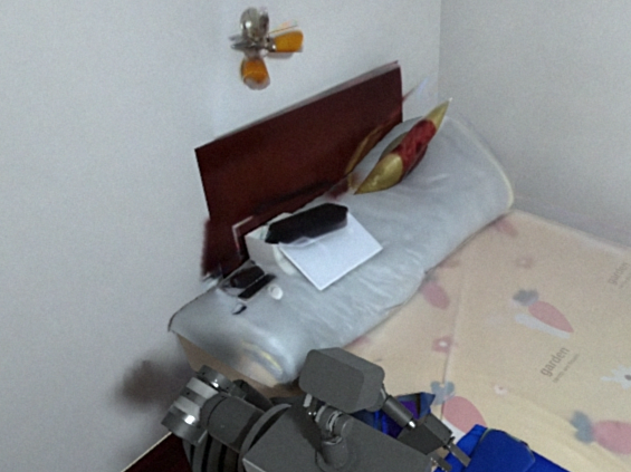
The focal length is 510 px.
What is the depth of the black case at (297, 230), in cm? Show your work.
Real span ≈ 36.2 cm
Endpoints: (264, 243), (348, 211)
Span in the image = √((348 − 264)² + (243 − 211)²) = 90 px
Distance = focal length × real span ÷ span in the image = 510 × 36.2 ÷ 90 = 205.1 cm
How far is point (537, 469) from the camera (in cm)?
148.4
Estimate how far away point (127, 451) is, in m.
2.14
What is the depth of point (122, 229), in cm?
174.6
